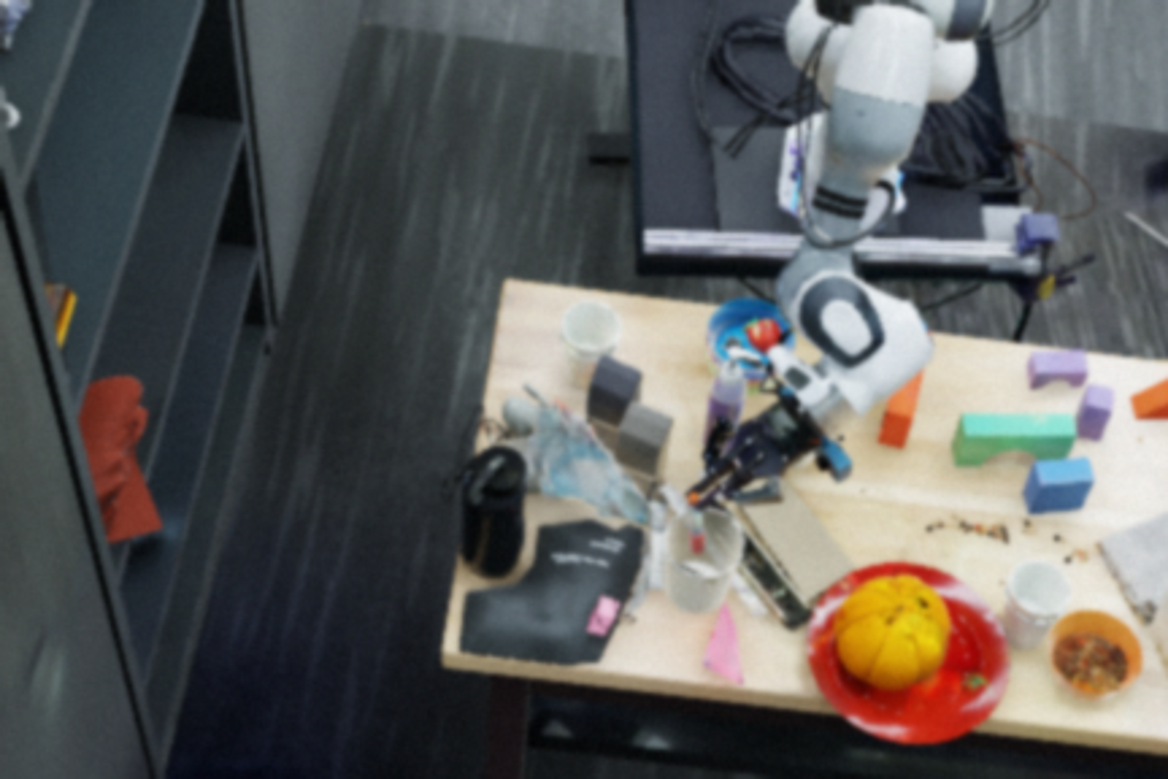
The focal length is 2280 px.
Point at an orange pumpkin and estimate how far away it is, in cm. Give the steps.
Position in the image: (880, 626)
Edge pixels: (832, 632), (949, 632)
Apparent span = 949 - 832 = 117 px
Actual span: about 14.2 cm
Depth = focal length * actual span / apparent span = 2280 * 14.2 / 117 = 276.7 cm
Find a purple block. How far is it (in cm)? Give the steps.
Position in the image: (1096, 409)
Edge pixels: (1086, 437), (1103, 386)
Apparent span = sqrt((1103 - 1086)^2 + (437 - 386)^2) = 54 px
Actual span: about 7.7 cm
Depth = focal length * actual span / apparent span = 2280 * 7.7 / 54 = 325.1 cm
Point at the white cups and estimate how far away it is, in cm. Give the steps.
Position in the image: (585, 331)
Edge pixels: (562, 328), (621, 328)
Apparent span = 621 - 562 = 59 px
Actual span: about 7.9 cm
Depth = focal length * actual span / apparent span = 2280 * 7.9 / 59 = 305.3 cm
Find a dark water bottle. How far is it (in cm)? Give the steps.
Position in the image: (501, 517)
Edge pixels: (462, 516), (524, 519)
Apparent span = sqrt((524 - 462)^2 + (519 - 516)^2) = 62 px
Actual span: about 7.5 cm
Depth = focal length * actual span / apparent span = 2280 * 7.5 / 62 = 275.8 cm
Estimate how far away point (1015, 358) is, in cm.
316.1
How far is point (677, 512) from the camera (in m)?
2.953
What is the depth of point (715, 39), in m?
3.496
